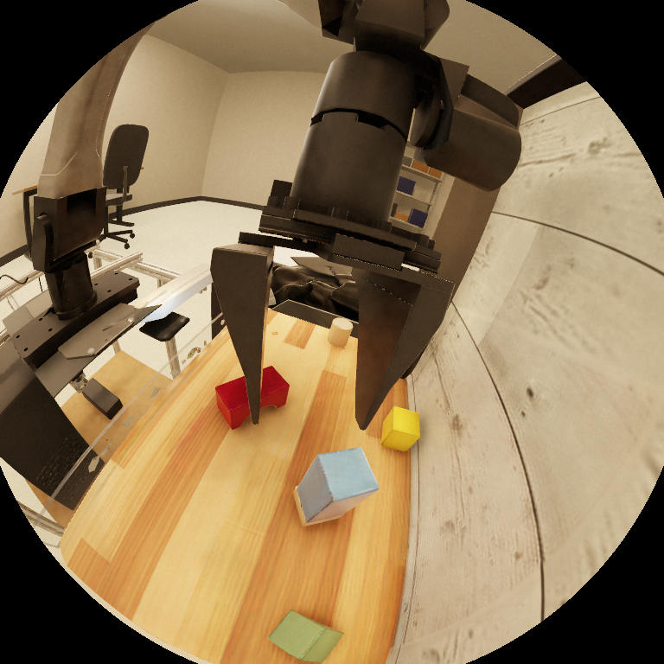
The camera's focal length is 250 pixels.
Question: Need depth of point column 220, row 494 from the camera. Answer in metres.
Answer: 0.141 metres

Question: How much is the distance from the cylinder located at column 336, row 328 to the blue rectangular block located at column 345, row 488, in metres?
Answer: 0.225 metres

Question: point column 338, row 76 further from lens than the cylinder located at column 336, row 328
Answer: no

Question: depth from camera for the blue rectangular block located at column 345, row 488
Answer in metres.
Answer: 0.106 metres

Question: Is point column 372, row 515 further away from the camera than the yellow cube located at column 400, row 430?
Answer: no

